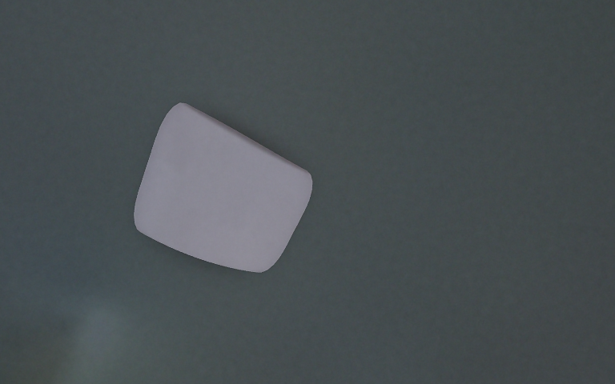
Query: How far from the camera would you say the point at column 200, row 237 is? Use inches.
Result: 6.4
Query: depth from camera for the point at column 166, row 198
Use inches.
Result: 6.2
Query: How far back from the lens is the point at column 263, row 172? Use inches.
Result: 6.0
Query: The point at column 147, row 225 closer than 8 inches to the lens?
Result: yes
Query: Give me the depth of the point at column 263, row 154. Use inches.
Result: 5.9
